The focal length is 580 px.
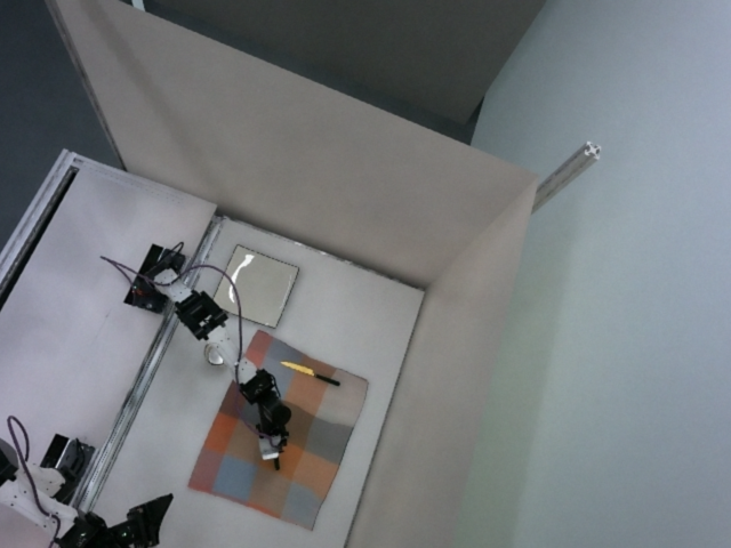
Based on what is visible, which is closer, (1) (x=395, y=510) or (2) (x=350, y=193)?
(1) (x=395, y=510)

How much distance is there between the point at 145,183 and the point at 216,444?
858 millimetres

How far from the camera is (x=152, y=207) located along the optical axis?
184.9 centimetres

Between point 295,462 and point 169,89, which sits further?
point 295,462

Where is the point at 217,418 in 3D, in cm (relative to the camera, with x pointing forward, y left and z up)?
(170.9, 43.7, -42.7)

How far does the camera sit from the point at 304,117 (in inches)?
49.64

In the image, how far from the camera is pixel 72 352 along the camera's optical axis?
5.527 feet

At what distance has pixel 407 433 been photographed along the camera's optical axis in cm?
148.8

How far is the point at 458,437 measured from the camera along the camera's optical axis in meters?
1.085

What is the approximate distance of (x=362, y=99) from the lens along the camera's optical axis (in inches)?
118.19

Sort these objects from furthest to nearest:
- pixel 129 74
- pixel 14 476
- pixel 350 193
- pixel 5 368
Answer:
pixel 5 368 > pixel 350 193 > pixel 129 74 > pixel 14 476

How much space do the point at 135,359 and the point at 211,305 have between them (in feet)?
1.418

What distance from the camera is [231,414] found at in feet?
5.640

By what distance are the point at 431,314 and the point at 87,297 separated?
3.394 ft

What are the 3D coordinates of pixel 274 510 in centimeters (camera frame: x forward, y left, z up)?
(166.9, 26.2, -68.5)

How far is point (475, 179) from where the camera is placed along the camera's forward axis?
1266mm

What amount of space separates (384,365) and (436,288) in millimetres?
303
